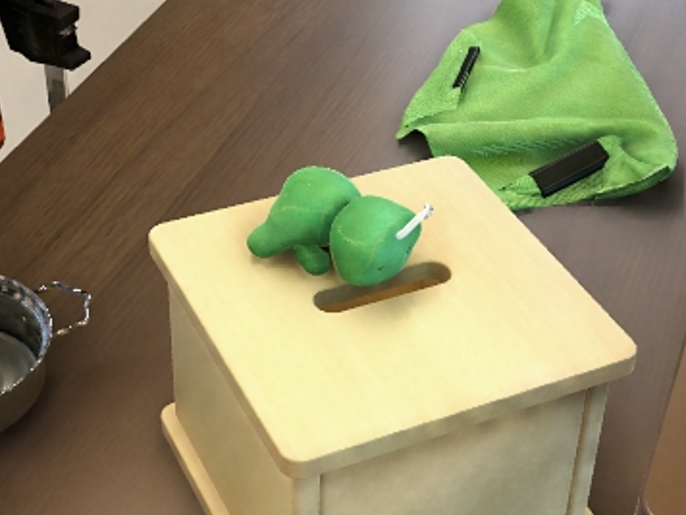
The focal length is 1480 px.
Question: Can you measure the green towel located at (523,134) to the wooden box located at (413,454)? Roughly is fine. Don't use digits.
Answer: thirty-four centimetres

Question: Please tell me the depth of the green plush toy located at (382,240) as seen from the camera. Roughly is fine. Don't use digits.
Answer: fifty-seven centimetres

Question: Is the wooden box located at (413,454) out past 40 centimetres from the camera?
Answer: yes

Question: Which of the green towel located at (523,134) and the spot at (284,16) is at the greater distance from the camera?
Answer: the spot at (284,16)

